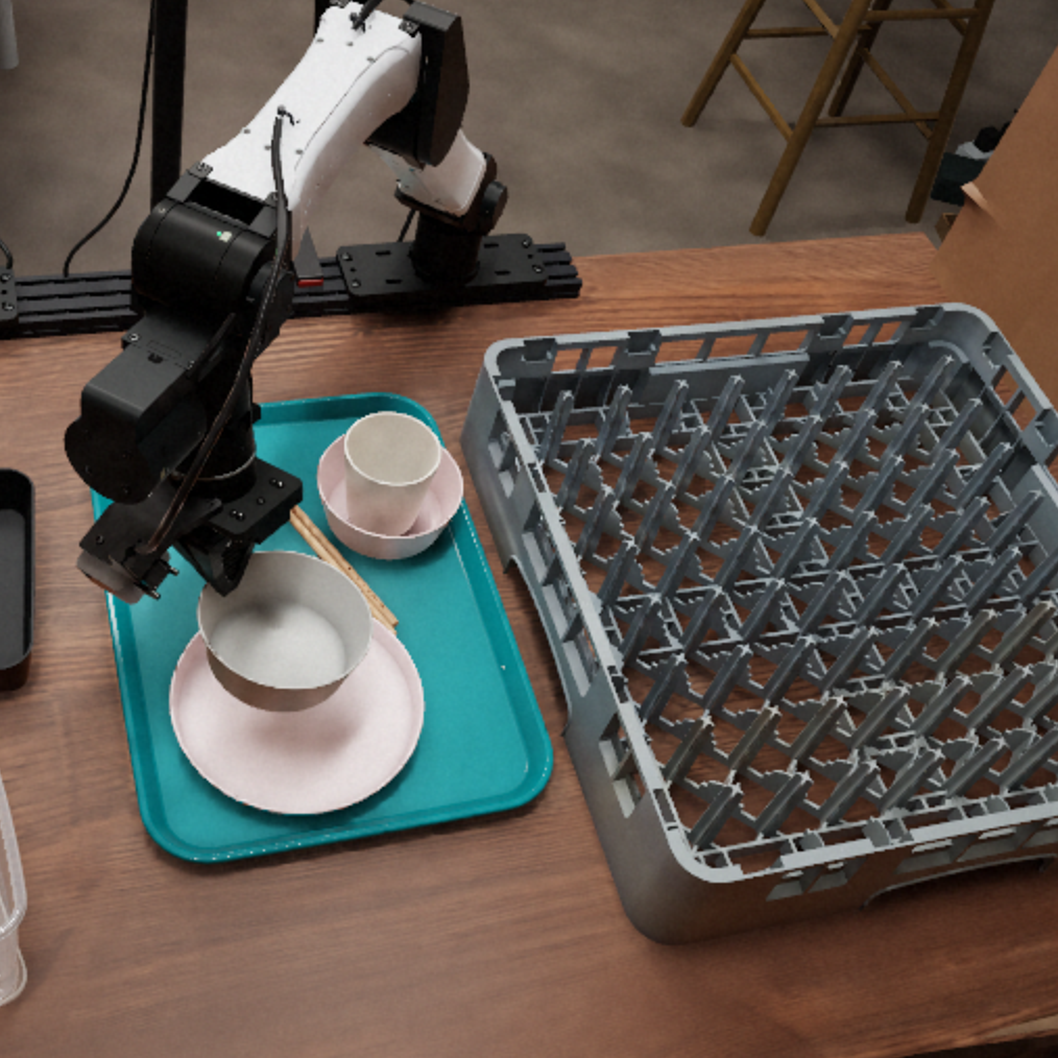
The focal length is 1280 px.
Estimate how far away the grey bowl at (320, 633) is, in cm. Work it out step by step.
Actual span ≈ 11.9 cm
Edge pixels: (212, 672), (358, 586)
Apparent span = √((358 − 212)² + (672 − 586)²) = 169 px
Distance = focal length × actual span / apparent span = 1280 × 11.9 / 169 = 90.1 cm
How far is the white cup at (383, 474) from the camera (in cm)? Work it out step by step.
Actual span ≈ 7.0 cm
Edge pixels: (344, 474), (433, 474)
Apparent span = 433 − 344 = 89 px
Distance = focal length × actual span / apparent span = 1280 × 7.0 / 89 = 100.7 cm
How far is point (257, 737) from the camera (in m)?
0.933
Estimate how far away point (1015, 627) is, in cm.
102.4
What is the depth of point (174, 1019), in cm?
81.6
